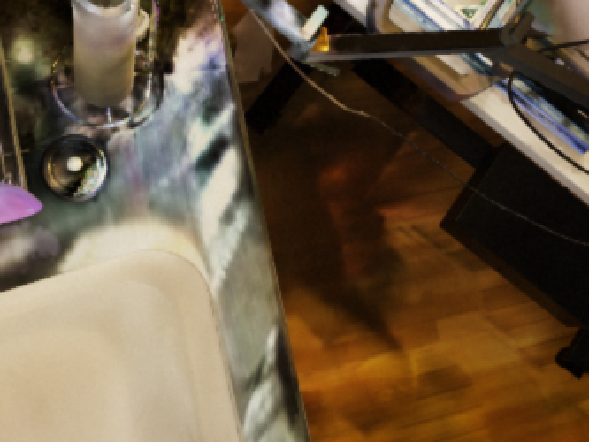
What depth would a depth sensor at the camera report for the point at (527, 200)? 191 cm
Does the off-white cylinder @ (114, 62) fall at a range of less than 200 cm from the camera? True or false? true
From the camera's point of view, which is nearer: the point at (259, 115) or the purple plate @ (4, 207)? the purple plate @ (4, 207)
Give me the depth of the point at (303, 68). 188 cm
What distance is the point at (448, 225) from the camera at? 190 cm
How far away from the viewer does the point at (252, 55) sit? 198 cm
